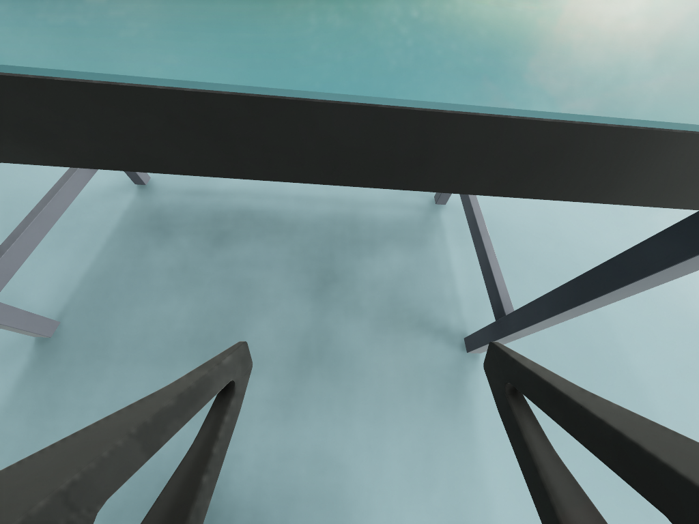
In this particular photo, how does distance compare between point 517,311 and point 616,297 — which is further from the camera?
point 517,311

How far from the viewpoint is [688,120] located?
0.389 ft

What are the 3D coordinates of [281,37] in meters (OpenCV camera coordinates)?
(-0.037, -0.121, 0.135)

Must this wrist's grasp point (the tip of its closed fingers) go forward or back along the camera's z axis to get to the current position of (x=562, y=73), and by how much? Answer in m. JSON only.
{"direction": "forward", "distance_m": 0.032}

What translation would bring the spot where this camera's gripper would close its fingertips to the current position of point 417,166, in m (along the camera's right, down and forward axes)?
(0.031, -0.091, 0.034)

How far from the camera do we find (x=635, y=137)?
0.121 metres

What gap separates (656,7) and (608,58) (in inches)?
6.62

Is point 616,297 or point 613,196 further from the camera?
point 616,297

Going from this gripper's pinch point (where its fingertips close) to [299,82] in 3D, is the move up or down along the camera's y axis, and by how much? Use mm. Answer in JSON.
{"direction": "up", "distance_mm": 117}

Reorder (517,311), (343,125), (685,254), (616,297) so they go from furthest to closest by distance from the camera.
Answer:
(517,311) → (616,297) → (685,254) → (343,125)

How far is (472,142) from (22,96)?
20.7 centimetres

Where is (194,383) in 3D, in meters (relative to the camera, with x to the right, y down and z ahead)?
(-0.044, 0.035, 0.072)

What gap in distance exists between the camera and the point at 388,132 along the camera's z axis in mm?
121

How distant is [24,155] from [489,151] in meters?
0.250

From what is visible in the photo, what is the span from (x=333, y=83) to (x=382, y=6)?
0.116 metres

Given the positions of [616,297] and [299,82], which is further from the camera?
[616,297]

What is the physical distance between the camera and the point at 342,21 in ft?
0.501

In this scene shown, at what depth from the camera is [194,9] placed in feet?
0.479

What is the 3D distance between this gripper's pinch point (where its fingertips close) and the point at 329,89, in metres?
0.115

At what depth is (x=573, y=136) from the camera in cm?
12.1

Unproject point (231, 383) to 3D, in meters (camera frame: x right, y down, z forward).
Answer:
(-0.044, 0.045, 0.093)

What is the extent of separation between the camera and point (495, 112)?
114mm

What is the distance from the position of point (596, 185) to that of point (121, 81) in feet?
0.810

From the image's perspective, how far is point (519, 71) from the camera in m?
0.134

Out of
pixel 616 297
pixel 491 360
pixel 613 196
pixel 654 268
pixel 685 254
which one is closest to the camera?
pixel 491 360

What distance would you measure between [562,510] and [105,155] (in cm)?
23.8

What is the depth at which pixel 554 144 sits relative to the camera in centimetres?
12.5
